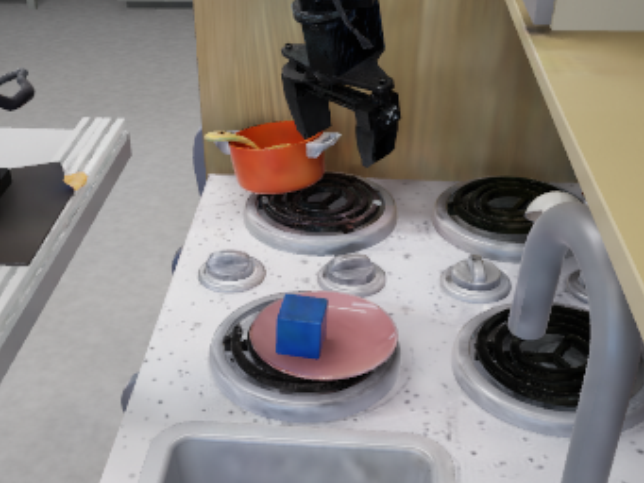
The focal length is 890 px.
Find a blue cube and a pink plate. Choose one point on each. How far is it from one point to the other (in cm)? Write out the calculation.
Blue cube: pixel (303, 333), depth ≈ 57.1 cm
Pink plate: pixel (365, 325), depth ≈ 61.1 cm
Gap in the image plane ≈ 4.5 cm
Depth gap = 61.1 - 57.1 = 4.0 cm
Straight-line distance = sqrt(gap in the image plane^2 + depth gap^2) = sqrt(4.5^2 + 4.0^2) = 6.0 cm
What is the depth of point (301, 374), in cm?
55.8
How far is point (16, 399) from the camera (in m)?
1.522
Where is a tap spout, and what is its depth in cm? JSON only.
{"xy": [580, 225], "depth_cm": 35.9}
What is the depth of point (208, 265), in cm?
70.2
